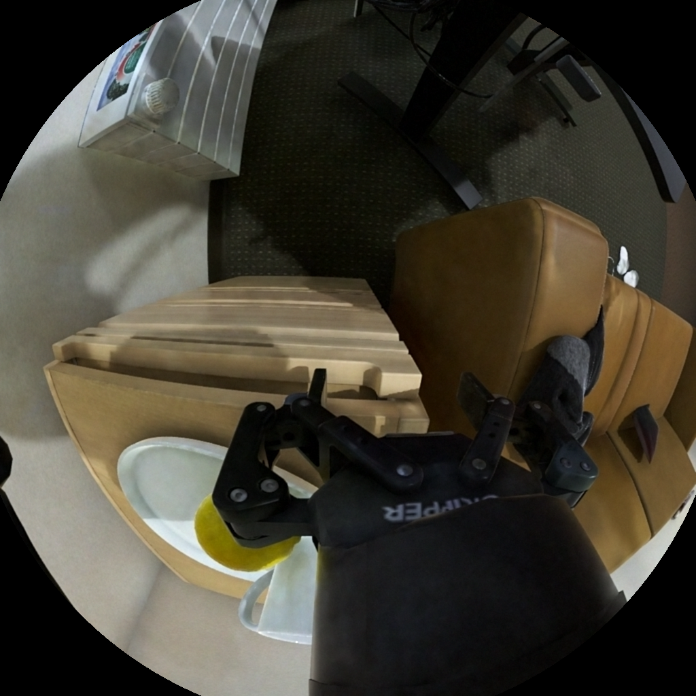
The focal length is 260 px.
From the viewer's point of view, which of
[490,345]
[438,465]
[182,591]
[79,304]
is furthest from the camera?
[182,591]

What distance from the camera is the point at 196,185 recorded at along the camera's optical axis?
0.535 metres

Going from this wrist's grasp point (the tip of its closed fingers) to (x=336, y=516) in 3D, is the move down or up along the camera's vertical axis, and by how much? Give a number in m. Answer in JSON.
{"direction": "down", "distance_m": 0.029}

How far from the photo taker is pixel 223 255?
78.1 centimetres

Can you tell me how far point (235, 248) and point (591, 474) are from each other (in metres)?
0.952

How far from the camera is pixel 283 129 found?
2.090ft

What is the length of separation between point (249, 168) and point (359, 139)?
1.240 feet

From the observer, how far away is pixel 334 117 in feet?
2.054

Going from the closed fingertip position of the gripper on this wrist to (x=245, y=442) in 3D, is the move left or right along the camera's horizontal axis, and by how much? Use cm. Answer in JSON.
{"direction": "left", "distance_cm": 6.8}

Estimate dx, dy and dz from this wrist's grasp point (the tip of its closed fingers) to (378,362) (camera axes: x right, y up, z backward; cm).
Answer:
(-1.0, 0.8, -0.4)

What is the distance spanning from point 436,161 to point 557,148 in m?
0.668

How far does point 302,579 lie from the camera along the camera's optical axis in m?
0.137

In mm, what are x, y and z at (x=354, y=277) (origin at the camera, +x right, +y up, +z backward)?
(21, 230, -831)

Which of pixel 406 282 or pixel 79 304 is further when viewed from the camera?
pixel 406 282

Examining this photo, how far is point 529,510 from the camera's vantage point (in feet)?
0.110

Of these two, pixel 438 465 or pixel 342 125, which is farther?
pixel 342 125

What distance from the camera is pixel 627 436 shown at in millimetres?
544

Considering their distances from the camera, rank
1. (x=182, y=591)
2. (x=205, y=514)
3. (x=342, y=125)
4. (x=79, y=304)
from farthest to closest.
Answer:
(x=342, y=125) → (x=182, y=591) → (x=79, y=304) → (x=205, y=514)

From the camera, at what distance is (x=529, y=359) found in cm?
17.2

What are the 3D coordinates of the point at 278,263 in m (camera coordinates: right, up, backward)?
(-0.231, 0.280, -0.810)

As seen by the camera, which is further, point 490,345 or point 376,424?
point 490,345

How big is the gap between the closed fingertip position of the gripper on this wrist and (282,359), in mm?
76

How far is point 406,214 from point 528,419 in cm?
80.6

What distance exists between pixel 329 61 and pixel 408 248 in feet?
2.723

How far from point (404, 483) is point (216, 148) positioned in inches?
26.46

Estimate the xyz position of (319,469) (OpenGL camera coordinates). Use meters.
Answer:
(-0.012, -0.052, -0.103)

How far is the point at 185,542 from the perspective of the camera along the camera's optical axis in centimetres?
22.0
